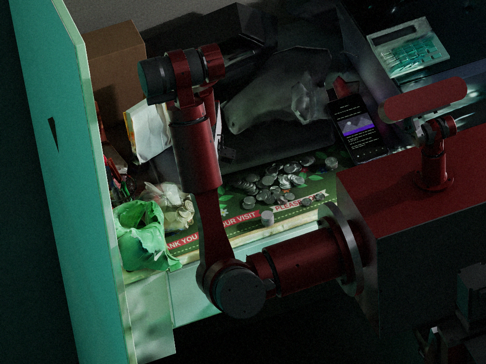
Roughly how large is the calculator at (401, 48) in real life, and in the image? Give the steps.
Actual size ≈ 13.5 cm
Opposite edges: (377, 57), (437, 37)
Apparent size = √((437 − 377)² + (57 − 37)²) = 63 px
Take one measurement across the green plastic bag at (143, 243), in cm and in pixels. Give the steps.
Actual size ≈ 14.1 cm
Opposite edges: (128, 202), (153, 269)
Apparent size = √((153 − 128)² + (269 − 202)²) = 72 px
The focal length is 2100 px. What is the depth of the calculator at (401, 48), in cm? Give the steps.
Distance = focal length × actual size ÷ apparent size = 2100 × 13.5 ÷ 63 = 450.0 cm
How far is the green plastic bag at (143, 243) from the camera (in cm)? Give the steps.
Distance = focal length × actual size ÷ apparent size = 2100 × 14.1 ÷ 72 = 411.2 cm
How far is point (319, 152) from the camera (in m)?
4.345
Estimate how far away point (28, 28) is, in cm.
415.3
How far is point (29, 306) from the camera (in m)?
5.009
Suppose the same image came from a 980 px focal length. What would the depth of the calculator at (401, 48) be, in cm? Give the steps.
Distance = focal length × actual size ÷ apparent size = 980 × 13.5 ÷ 63 = 210.0 cm
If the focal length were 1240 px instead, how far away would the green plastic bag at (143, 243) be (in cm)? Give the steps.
Distance = focal length × actual size ÷ apparent size = 1240 × 14.1 ÷ 72 = 242.8 cm
